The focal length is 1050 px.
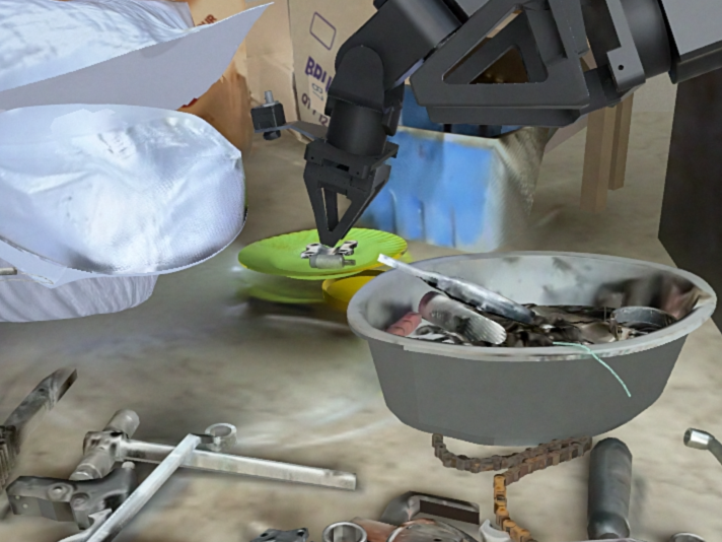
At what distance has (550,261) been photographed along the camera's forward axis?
2.910 ft

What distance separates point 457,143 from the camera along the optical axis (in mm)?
1093

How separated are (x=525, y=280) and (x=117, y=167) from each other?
14.15 inches

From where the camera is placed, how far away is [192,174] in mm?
935

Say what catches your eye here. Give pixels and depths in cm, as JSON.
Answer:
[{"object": "light brown wooden bench", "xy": [603, 152], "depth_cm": 123.3}]

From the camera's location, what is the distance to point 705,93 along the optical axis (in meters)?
0.927

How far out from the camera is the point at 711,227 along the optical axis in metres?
0.901

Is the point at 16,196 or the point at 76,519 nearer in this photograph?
the point at 76,519

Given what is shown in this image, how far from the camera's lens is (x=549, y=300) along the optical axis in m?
0.892

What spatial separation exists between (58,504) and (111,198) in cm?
30.1

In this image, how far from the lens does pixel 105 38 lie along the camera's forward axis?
0.822m

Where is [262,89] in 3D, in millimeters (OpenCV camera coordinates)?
(-127, -232, 1366)

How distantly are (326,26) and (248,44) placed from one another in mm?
114

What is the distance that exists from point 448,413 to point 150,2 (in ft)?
1.947

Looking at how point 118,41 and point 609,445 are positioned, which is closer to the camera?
point 609,445

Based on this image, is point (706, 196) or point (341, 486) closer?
point (341, 486)

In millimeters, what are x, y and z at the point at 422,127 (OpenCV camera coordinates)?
(73, -169, 1247)

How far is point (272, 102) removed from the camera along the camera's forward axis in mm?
1021
